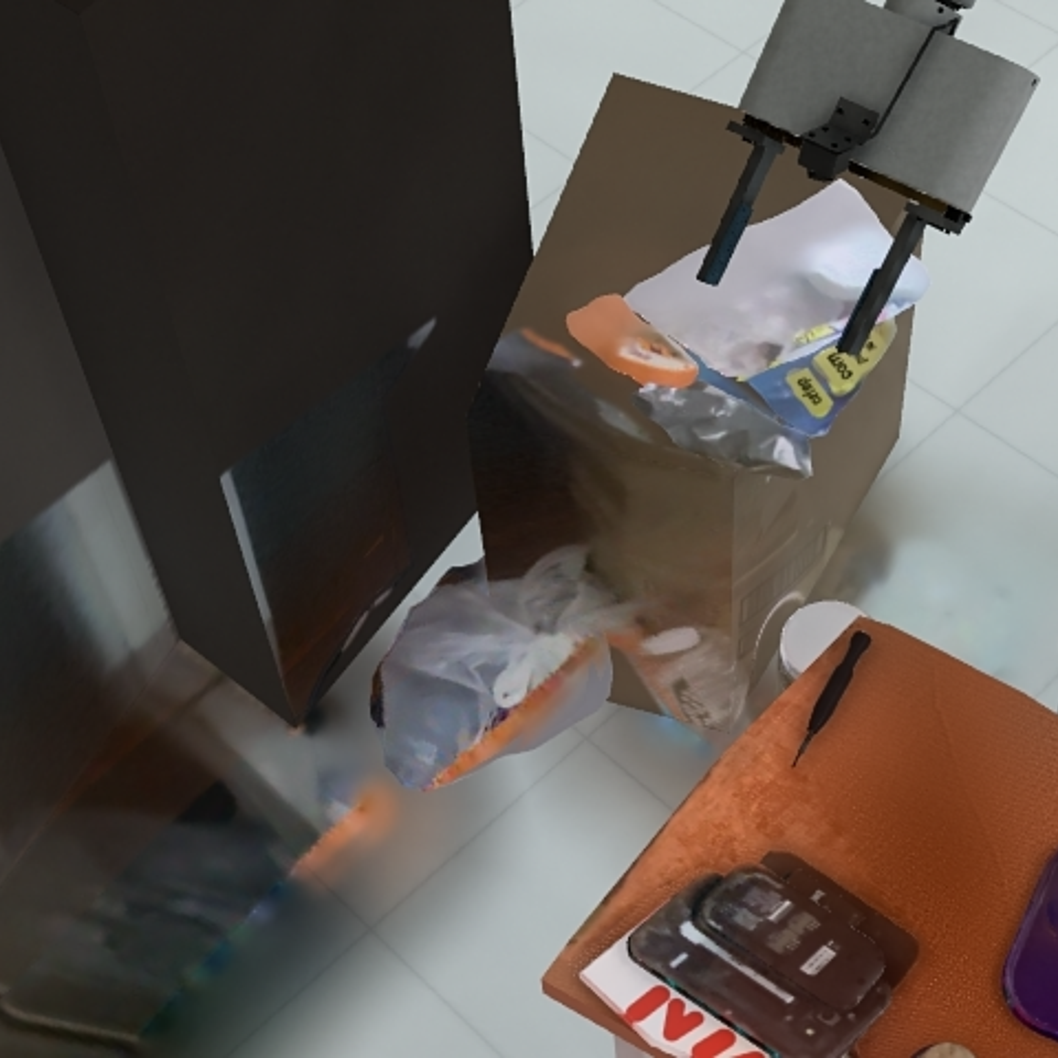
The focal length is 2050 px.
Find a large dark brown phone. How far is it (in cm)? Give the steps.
Location: (796, 1026)
Opposite edges: (659, 909), (859, 1038)
Size in the image = sqrt((859 - 659)^2 + (1038 - 909)^2) = 238 px
True size ≈ 14.7 cm
Distance from the camera = focal length * true size / size in the image = 2050 * 14.7 / 238 = 126.6 cm
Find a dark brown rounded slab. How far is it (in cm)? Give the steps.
Location: (768, 900)
Opposite edges: (716, 884), (870, 988)
Size in the image = sqrt((870 - 716)^2 + (988 - 884)^2) = 186 px
True size ≈ 11.6 cm
Distance from the camera = focal length * true size / size in the image = 2050 * 11.6 / 186 = 127.8 cm
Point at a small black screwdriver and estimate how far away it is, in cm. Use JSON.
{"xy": [821, 710], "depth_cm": 138.7}
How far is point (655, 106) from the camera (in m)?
2.005
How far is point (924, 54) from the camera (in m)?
1.199
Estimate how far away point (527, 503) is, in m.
1.852
